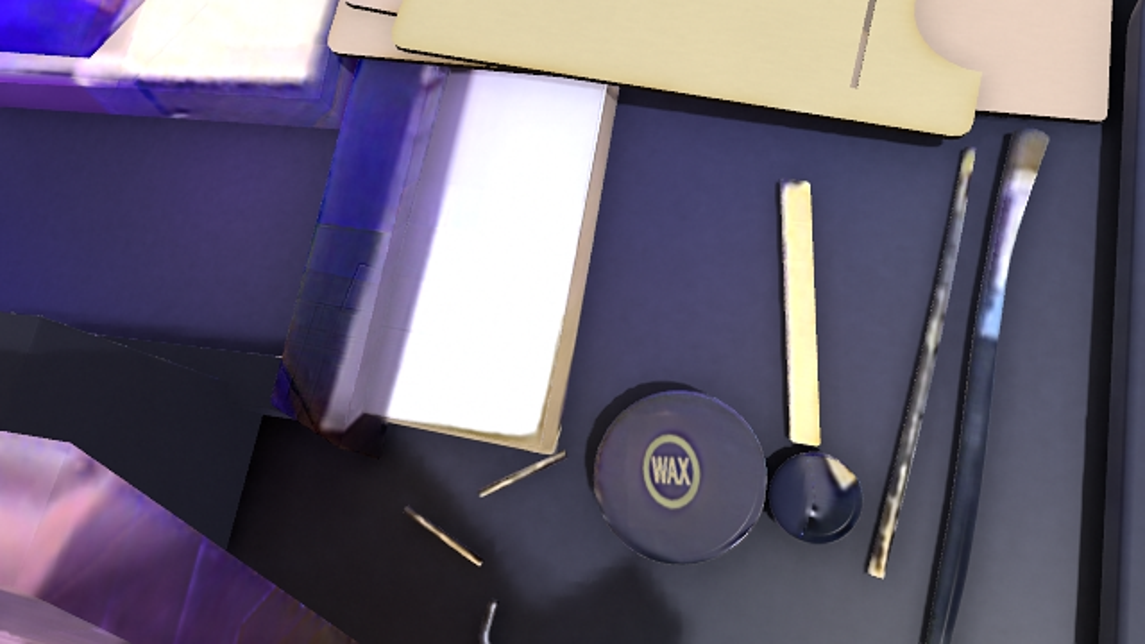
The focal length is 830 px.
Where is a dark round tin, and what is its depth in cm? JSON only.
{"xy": [712, 471], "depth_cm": 25.2}
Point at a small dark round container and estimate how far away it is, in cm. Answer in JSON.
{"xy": [804, 505], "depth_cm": 25.5}
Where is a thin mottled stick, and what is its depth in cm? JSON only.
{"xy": [899, 469], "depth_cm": 26.0}
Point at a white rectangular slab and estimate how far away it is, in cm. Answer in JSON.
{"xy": [498, 346], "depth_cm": 29.3}
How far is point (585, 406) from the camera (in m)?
0.30
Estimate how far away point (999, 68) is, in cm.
28.8
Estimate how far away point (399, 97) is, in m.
0.32
